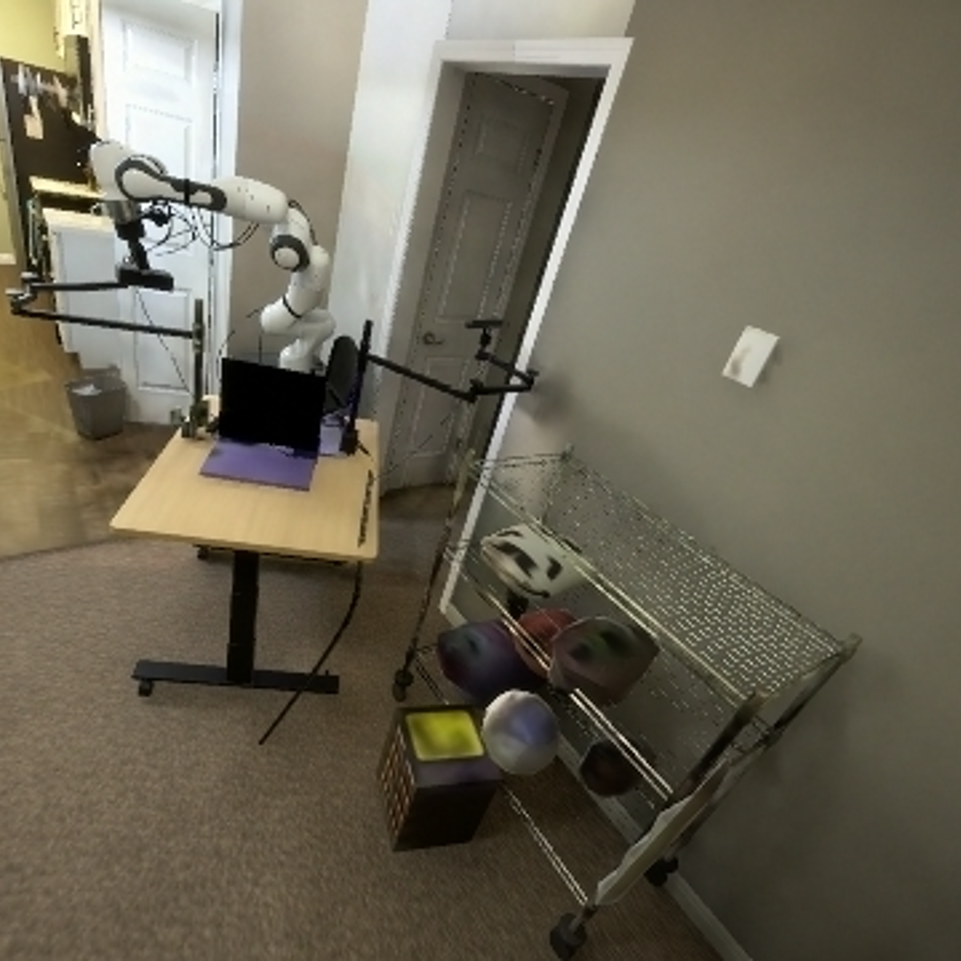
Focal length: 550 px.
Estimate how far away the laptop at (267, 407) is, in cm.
176.1
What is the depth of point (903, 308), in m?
1.06
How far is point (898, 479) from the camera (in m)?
1.10
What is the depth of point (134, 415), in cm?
320.8
